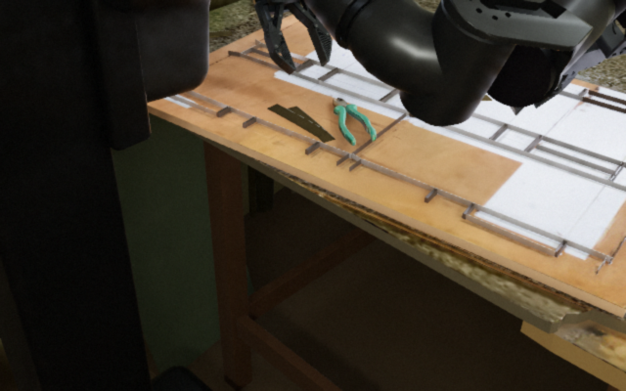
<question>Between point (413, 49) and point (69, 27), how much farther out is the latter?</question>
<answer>The front-to-back separation from point (413, 49) back to point (69, 27) is 216 mm.</answer>
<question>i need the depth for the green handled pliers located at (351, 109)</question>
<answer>Measured from the camera, the green handled pliers located at (351, 109) is 1251 mm away.</answer>
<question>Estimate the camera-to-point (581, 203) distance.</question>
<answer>The z-distance from the camera to point (581, 203) is 1061 mm.</answer>
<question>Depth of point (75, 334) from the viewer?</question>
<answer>Along the camera's viewing axis, point (75, 334) is 1064 mm out.</answer>
